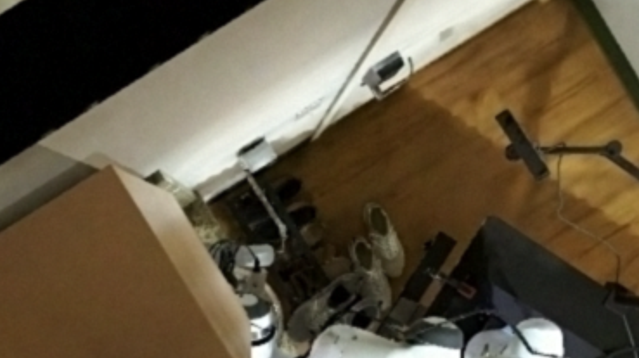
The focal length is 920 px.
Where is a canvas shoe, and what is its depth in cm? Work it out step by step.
Location: (378, 218)
Edge pixels: (372, 202), (396, 276)
Size in pixels = √((396 − 372)² + (276 − 202)²) = 78 px
Physical size ≈ 27.4 cm
Depth = focal length × physical size / size in pixels = 920 × 27.4 / 78 = 323.2 cm
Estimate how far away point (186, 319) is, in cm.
100.9
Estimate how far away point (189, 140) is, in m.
1.388
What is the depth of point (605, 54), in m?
3.248
